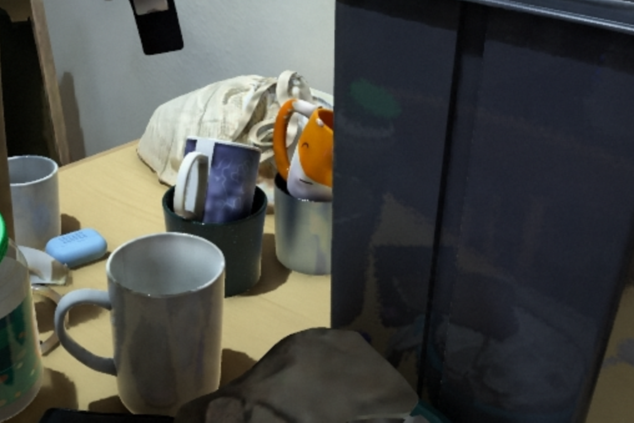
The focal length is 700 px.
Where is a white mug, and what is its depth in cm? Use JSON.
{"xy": [207, 192], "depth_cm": 67.4}
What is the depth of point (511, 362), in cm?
40.5
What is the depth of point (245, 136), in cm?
86.1
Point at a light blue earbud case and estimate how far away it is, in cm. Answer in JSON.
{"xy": [90, 243], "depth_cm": 74.3}
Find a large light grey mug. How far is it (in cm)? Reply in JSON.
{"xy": [150, 287], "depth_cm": 58.1}
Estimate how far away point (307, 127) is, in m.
0.708
